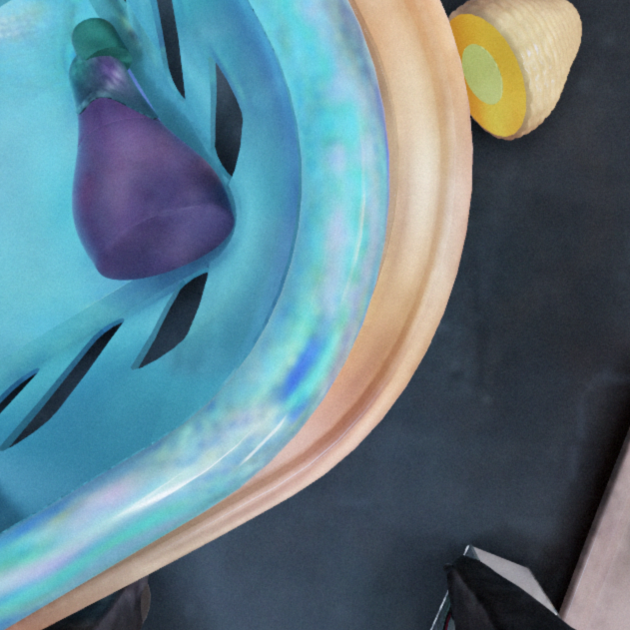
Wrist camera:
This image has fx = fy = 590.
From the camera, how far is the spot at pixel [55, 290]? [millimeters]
196 millimeters.
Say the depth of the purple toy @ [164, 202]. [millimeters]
148 millimeters.
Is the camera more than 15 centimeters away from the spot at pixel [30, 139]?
Yes.
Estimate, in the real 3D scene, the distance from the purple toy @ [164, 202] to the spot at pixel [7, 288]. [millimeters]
82 millimeters.
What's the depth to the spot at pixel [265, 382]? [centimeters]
7 centimeters.
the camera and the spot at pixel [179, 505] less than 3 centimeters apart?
No.
